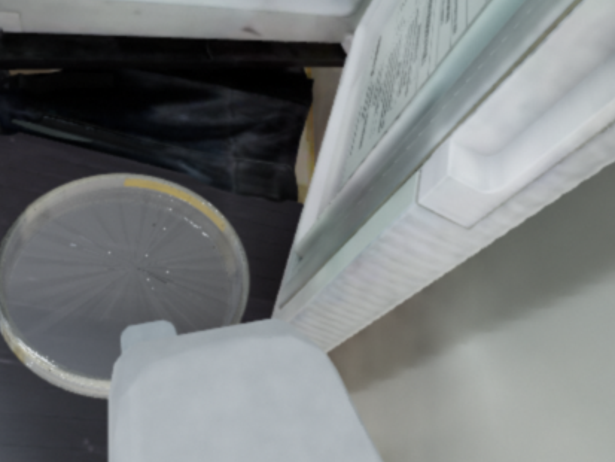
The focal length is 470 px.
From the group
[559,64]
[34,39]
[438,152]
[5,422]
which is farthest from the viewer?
[34,39]

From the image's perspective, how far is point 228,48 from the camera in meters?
0.435

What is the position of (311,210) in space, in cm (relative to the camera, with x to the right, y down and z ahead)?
(0.3, -1.3, 29.5)

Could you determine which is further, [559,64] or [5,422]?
[5,422]

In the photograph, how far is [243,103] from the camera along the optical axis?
1.459 feet

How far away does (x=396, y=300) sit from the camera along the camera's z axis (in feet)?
0.695

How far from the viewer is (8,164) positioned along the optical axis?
0.331 meters

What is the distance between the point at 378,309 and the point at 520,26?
0.434ft

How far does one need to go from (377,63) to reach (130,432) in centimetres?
28.4

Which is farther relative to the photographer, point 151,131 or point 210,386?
point 151,131

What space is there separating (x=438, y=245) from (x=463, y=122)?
0.046m

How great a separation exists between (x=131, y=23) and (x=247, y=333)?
348 millimetres

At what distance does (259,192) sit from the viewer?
1.310 ft

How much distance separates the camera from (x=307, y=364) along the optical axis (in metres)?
0.082

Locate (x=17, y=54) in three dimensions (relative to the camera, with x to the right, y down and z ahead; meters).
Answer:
(-0.205, -0.125, 0.339)

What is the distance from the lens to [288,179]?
0.420m

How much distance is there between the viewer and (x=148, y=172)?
1.216 ft
